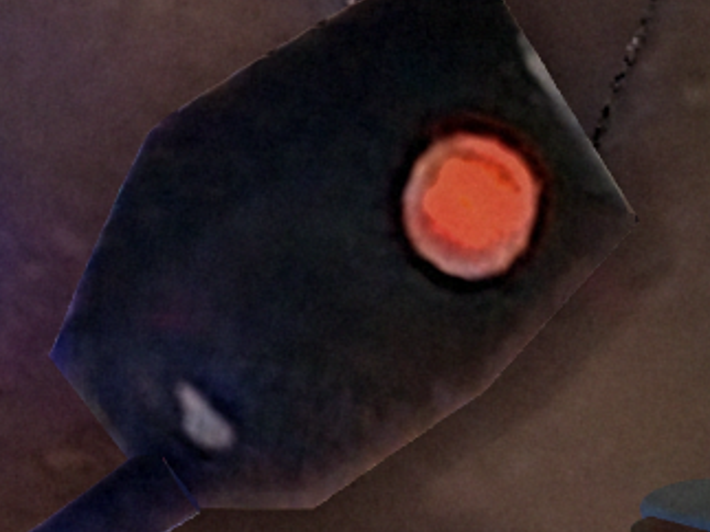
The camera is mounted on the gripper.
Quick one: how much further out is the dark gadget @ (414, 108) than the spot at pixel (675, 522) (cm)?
2.5 cm.
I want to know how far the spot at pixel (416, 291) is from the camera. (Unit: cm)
18.5 cm.
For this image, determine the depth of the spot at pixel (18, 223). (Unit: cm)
22.1 cm.
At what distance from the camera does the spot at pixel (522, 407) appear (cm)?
24.1 cm.
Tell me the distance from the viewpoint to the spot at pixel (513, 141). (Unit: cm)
17.9 cm.
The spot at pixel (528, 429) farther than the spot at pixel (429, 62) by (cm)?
7.0 cm.
